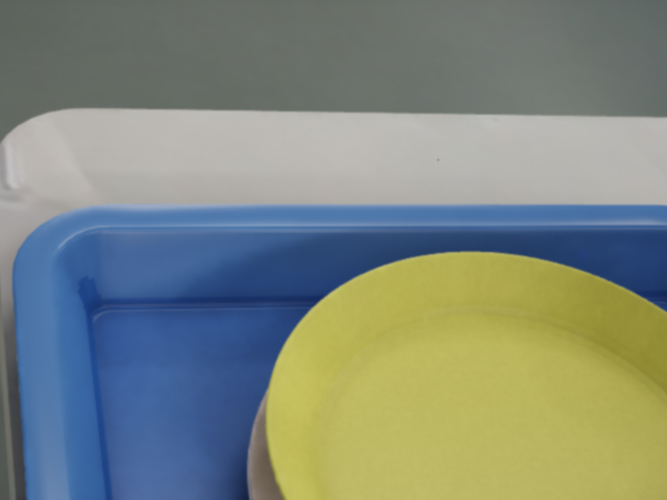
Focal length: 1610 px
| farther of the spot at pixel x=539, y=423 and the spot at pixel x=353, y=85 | The spot at pixel x=353, y=85 |
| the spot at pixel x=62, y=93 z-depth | 1881 millimeters |
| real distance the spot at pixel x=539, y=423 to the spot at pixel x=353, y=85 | 1443 millimeters |
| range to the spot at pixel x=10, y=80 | 1881 millimeters |
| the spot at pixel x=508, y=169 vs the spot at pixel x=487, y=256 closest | The spot at pixel x=487, y=256 |
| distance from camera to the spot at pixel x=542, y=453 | 562 millimeters |
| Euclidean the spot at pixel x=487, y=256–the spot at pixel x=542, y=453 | 83 millimeters |
